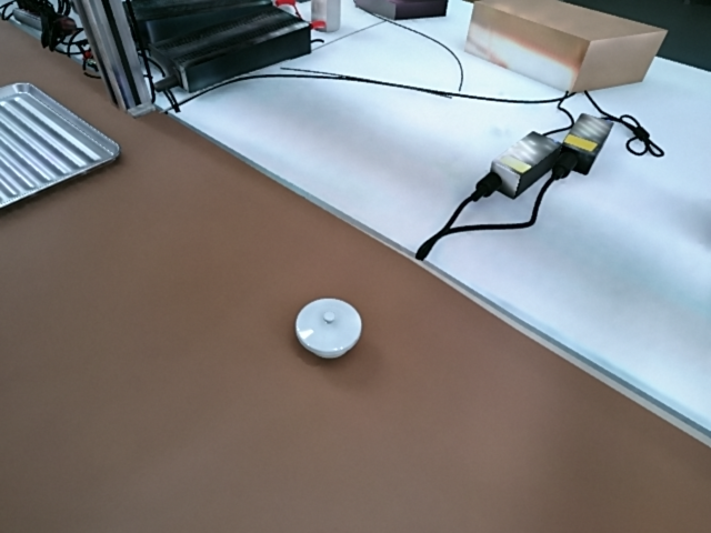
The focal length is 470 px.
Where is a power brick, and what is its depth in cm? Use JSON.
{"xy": [523, 171], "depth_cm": 51.3}
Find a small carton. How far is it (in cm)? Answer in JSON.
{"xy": [504, 32], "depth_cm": 75.2}
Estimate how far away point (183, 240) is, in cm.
46.4
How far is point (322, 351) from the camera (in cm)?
34.8
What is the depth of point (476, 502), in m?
0.306
